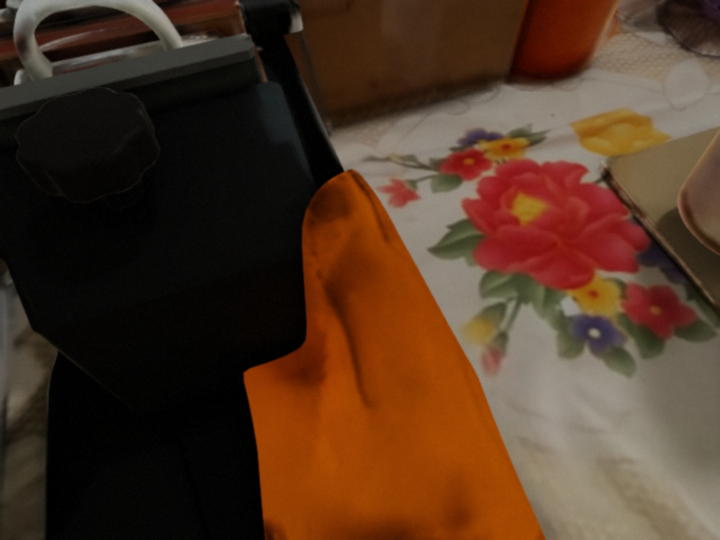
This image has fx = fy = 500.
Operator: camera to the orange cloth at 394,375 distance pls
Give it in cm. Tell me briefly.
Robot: Looks like 21.5 cm.
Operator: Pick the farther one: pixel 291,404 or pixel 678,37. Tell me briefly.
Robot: The more distant is pixel 678,37.
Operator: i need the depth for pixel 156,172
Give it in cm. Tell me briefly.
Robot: I'd estimate 20.1 cm.
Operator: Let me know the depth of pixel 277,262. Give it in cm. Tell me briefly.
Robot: I'd estimate 19.5 cm.
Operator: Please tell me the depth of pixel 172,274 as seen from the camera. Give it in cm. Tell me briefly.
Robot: About 18.8 cm.
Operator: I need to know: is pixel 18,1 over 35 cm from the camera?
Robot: no
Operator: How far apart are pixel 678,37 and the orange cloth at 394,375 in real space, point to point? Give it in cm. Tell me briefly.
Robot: Somewhere around 45.6 cm.
